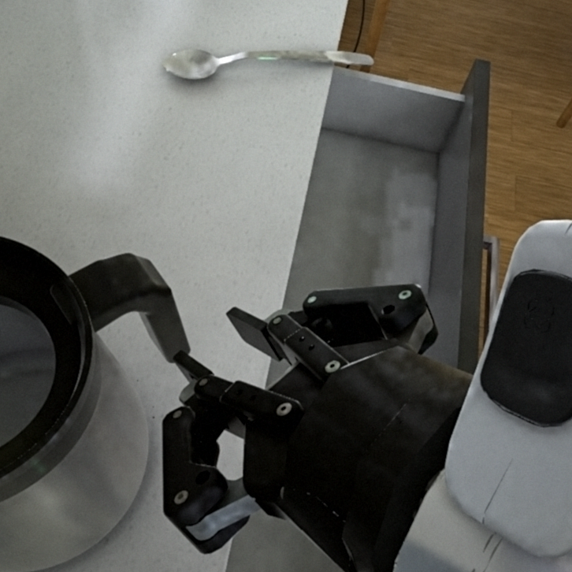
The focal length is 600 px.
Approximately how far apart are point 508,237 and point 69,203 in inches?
57.22

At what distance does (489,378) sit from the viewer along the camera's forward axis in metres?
0.131

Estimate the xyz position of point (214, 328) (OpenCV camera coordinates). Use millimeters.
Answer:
(-57, 34, 481)

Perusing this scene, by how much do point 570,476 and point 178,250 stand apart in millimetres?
432

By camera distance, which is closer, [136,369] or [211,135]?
[136,369]

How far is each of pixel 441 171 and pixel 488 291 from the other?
230mm

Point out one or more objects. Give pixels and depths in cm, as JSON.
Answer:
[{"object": "silver spoon", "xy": [202, 61], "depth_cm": 61.9}, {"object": "steel jug", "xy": [18, 492], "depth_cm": 27.3}]

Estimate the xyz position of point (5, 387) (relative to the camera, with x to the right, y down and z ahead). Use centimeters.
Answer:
(-20.1, 7.3, 43.1)

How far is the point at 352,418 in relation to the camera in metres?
0.174

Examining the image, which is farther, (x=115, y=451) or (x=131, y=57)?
(x=131, y=57)

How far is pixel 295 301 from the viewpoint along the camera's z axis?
0.684m

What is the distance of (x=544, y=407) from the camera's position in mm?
120

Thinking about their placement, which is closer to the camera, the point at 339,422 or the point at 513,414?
the point at 513,414

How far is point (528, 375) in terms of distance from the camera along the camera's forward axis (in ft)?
0.414

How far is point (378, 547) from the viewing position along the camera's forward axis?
0.498 feet

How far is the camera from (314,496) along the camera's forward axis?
0.176m

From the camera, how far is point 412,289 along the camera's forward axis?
0.249 m

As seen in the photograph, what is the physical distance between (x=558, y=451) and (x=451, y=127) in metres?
0.721
